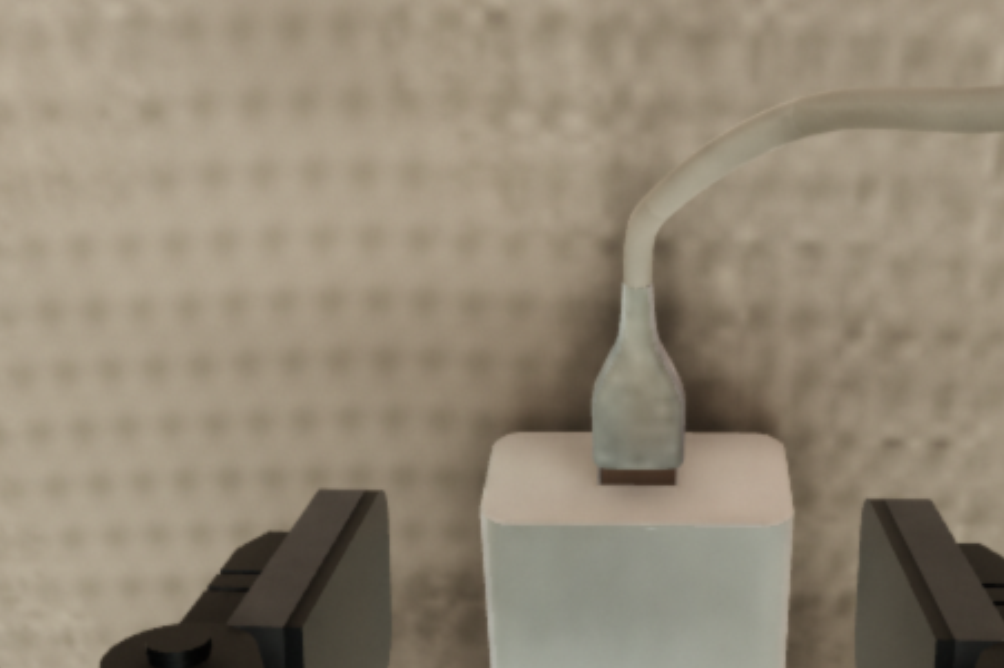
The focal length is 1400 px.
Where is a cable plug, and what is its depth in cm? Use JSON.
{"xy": [626, 444], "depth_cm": 22.1}
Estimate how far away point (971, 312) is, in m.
0.229
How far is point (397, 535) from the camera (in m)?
0.253
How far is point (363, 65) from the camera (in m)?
0.213
